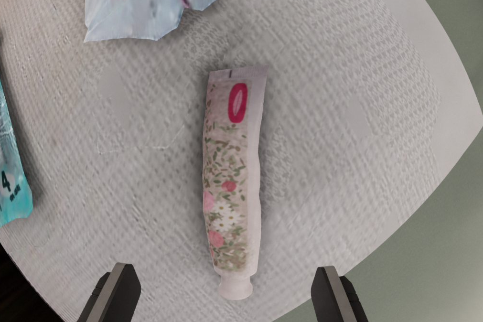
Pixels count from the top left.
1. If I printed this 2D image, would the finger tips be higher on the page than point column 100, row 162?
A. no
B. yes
A
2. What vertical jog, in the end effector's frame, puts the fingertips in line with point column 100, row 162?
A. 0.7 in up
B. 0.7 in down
A
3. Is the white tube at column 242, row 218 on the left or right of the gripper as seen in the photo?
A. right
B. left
A
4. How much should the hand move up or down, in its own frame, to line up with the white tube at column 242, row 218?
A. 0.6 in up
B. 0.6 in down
B
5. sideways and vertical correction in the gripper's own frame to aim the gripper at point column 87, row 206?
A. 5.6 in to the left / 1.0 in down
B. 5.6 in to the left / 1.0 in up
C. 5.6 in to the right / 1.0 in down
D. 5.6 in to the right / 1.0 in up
A
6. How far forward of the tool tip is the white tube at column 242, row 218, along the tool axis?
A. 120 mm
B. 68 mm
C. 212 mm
B
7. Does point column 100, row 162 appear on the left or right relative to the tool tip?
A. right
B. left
B
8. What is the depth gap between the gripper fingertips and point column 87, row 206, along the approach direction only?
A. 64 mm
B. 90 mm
B
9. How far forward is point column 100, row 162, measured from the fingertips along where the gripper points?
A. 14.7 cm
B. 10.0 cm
B
